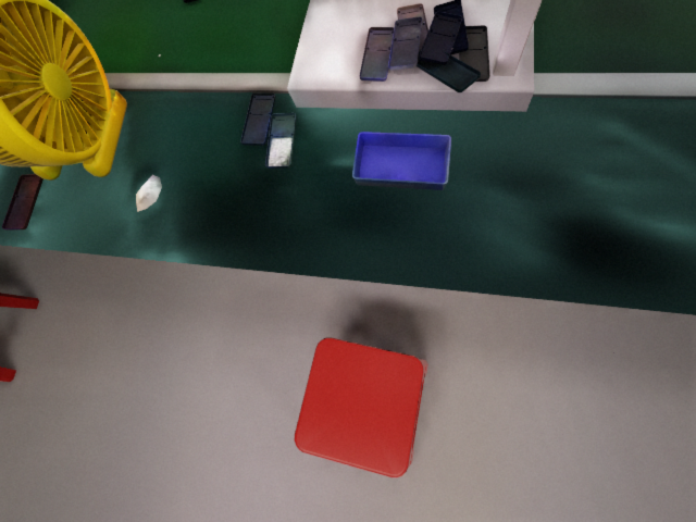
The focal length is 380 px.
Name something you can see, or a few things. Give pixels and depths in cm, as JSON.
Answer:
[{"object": "casing", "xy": [435, 44], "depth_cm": 69.9}, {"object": "small blue bin", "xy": [404, 151], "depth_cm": 72.0}]

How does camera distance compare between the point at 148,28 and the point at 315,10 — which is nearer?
the point at 315,10

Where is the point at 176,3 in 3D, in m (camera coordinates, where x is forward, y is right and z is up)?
(0.941, -0.424, 0.637)

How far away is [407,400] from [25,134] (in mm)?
913

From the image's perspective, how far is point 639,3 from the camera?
765 mm

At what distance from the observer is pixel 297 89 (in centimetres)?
73.8

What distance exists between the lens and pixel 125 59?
35.46 inches

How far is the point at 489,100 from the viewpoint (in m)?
0.703

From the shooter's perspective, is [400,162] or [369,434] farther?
[369,434]

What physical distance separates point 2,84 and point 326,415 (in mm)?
904

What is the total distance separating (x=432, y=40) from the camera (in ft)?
2.303

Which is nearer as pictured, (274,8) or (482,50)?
(482,50)

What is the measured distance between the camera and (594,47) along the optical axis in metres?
0.745

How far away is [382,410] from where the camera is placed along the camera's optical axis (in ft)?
3.038

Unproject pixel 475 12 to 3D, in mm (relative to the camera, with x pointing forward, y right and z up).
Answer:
(741, 249, 485)

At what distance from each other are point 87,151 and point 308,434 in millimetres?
780

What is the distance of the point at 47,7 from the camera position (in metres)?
0.655

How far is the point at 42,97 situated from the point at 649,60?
43.38 inches
